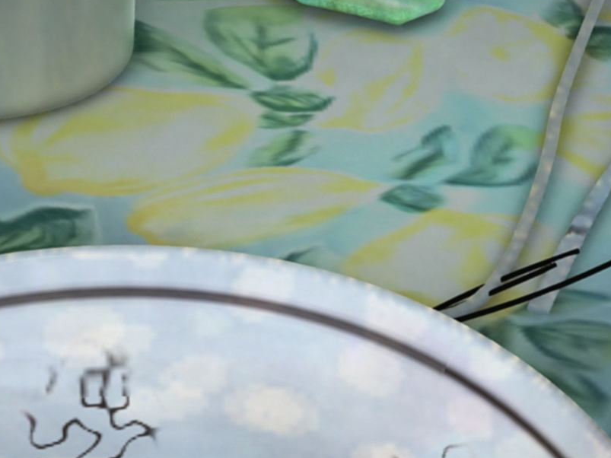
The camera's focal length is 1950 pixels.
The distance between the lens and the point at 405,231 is 0.748 m.
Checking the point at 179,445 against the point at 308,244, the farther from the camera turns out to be the point at 308,244.
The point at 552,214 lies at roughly 0.755 m from the camera.
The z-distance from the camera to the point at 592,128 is 0.800 m.
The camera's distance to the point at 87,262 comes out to 0.621 m.
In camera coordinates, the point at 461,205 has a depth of 0.761 m.
